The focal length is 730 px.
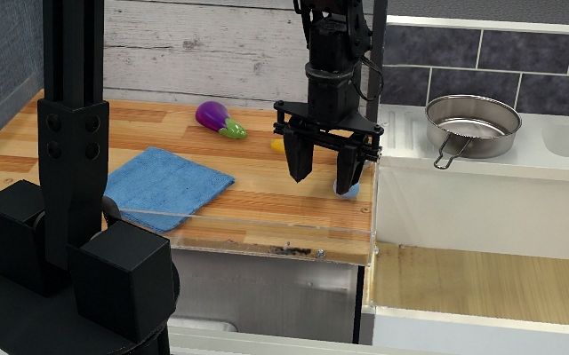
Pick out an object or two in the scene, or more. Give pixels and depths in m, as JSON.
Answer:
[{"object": "silver saucepan", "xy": [488, 131], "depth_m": 0.779}, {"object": "purple toy eggplant", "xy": [221, 124], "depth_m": 0.767}]

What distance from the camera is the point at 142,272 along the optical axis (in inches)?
13.80

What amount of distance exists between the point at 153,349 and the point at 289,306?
275mm

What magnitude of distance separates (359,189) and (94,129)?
1.214ft

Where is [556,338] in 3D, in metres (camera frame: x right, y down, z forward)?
(0.259, 0.154, 0.692)

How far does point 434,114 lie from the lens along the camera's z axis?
2.575ft

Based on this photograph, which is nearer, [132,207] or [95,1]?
[95,1]

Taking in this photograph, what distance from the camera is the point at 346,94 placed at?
0.595m

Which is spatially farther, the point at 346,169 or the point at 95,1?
the point at 346,169

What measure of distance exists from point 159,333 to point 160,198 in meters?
0.274

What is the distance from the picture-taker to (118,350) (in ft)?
1.191

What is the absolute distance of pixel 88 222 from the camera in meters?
0.375

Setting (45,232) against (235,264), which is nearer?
(45,232)

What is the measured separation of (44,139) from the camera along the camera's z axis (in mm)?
354

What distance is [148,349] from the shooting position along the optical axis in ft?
1.302

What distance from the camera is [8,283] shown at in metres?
0.405

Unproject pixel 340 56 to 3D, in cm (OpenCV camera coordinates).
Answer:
(4.4, -9.4, 56.3)

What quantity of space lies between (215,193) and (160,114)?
186mm
